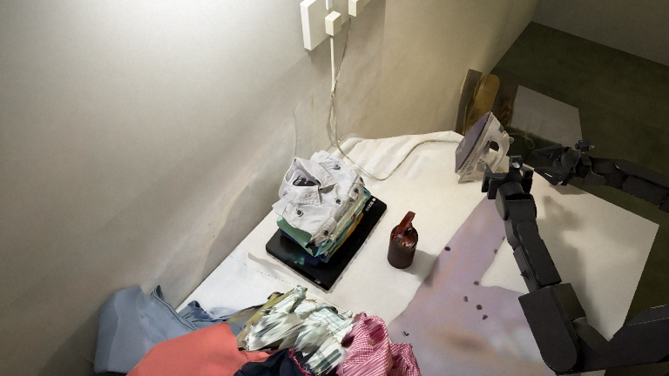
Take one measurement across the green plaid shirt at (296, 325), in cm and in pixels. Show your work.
Real size: about 17.3 cm
Edges: (264, 315), (343, 341)
Apparent size = sqrt((343 - 264)^2 + (341 - 315)^2) = 83 px
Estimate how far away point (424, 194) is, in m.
1.415
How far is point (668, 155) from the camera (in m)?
2.505
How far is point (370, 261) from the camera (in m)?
1.283
